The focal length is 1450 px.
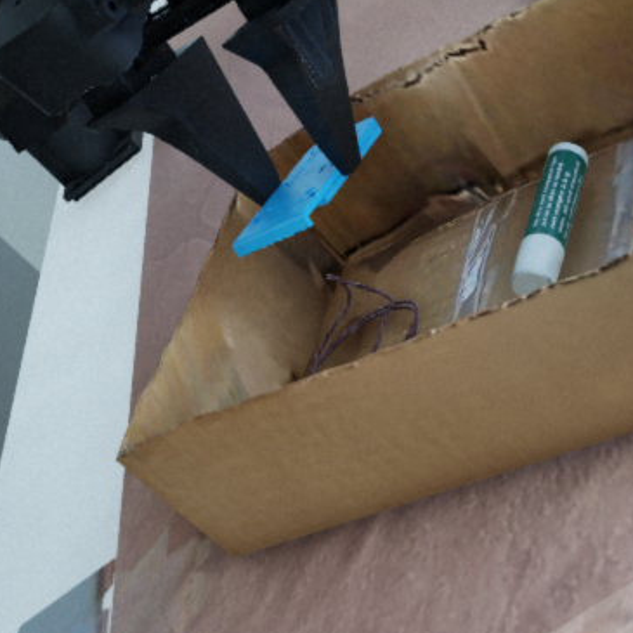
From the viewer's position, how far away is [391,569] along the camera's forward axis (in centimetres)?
48.4

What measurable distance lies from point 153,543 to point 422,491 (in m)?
0.156

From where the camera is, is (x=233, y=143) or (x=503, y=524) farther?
(x=233, y=143)

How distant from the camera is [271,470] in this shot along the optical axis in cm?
50.6

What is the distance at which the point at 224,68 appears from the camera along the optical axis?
100.0 cm

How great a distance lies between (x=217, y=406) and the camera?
57.3 centimetres

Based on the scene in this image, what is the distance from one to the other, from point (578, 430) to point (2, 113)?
25.8cm

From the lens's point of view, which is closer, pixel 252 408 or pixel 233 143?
pixel 252 408

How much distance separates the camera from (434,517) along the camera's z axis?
1.600ft

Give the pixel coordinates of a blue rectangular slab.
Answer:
[266, 228]

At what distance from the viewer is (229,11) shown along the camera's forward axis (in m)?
1.092

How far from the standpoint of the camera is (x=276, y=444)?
1.617 ft

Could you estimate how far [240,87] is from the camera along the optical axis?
94.8cm

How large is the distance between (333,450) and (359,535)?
41mm

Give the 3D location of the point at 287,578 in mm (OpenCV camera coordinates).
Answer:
(-10, 94, 523)

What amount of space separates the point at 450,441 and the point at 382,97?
0.185 metres

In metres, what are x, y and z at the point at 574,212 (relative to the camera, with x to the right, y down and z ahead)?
(0.097, -0.039, 0.540)

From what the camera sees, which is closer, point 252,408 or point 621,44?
point 252,408
